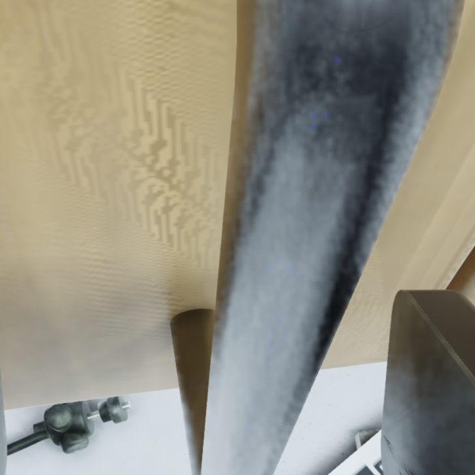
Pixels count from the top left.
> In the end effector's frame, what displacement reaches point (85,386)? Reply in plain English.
Point (85,386) is 0.019 meters left, 0.027 meters down and 0.053 meters forward.
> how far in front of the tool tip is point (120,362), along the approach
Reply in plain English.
Roughly 0.046 meters.
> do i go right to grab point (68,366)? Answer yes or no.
no
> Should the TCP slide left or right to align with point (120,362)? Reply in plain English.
Left!
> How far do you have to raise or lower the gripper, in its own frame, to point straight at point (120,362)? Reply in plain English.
In the tool frame, the vertical correction needed to align with point (120,362) is 0.019 meters down.
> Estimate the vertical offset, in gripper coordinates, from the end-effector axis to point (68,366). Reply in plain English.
For the arm to point straight at point (68,366), its up/down shift in the gripper frame is 0.019 meters down.
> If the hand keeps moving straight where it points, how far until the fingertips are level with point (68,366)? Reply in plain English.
Approx. 0.045 meters.
